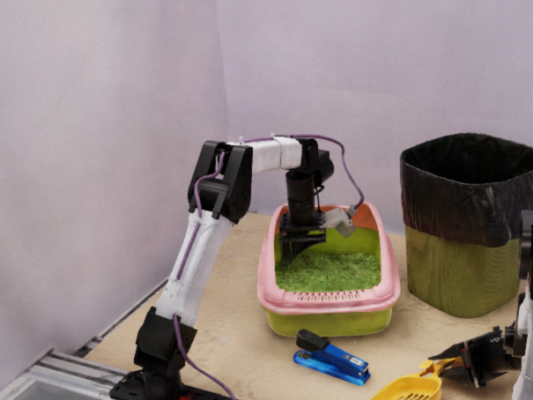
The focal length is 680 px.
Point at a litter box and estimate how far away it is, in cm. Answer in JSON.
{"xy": [381, 317], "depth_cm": 131.3}
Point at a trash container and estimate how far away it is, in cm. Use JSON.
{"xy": [495, 183], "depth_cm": 120.7}
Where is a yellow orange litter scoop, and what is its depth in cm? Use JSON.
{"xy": [410, 388], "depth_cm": 118.6}
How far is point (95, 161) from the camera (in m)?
1.362
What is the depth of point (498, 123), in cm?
153.0
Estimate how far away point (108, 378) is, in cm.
125.7
